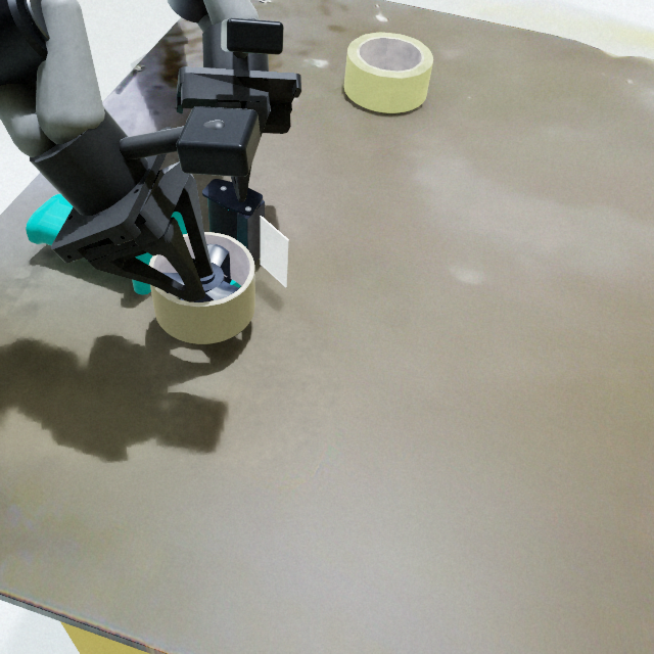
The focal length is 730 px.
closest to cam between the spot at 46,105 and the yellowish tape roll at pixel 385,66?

The spot at 46,105.

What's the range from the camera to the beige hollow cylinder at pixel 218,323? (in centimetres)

58.2 centimeters.

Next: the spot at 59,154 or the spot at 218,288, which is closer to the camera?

The spot at 59,154.

